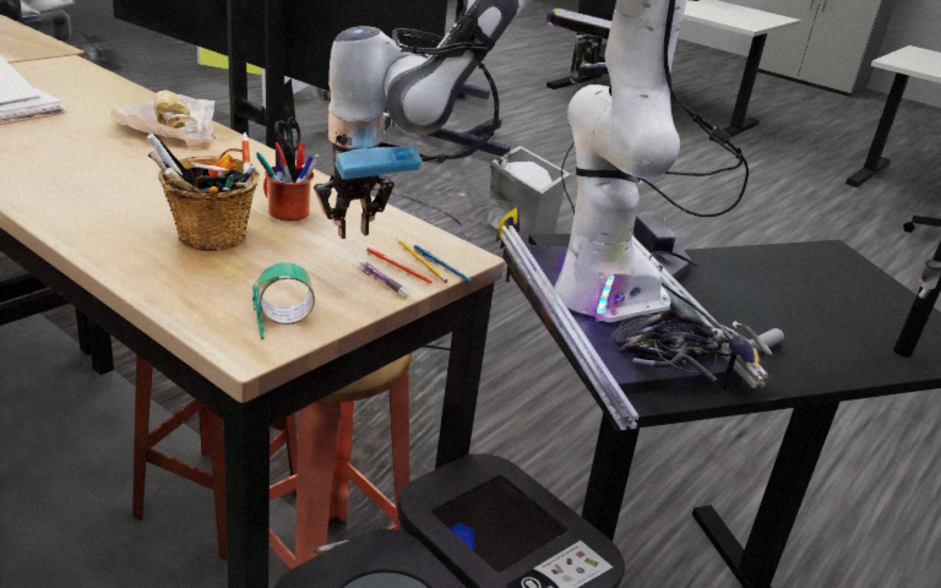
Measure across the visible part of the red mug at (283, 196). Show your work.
Actual size ≈ 8.3 cm
Edge pixels: (266, 196), (311, 197)
Apparent size = √((311 - 266)² + (197 - 196)²) = 45 px
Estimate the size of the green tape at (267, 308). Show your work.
Actual size ≈ 9.5 cm
Edge pixels: (277, 263), (293, 323)
Apparent size = √((293 - 277)² + (323 - 263)²) = 62 px
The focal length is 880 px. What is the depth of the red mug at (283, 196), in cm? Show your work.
Depth = focal length · actual size / apparent size = 880 · 8.3 / 45 = 162.3 cm
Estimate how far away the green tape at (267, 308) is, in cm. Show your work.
Depth = focal length · actual size / apparent size = 880 · 9.5 / 62 = 134.8 cm
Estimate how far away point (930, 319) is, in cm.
179.9
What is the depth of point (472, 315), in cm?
163.0
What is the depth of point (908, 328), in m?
1.638
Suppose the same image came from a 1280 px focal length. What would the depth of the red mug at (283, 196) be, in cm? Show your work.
Depth = focal length · actual size / apparent size = 1280 · 8.3 / 45 = 236.1 cm
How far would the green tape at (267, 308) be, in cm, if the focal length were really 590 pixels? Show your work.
Depth = focal length · actual size / apparent size = 590 · 9.5 / 62 = 90.4 cm
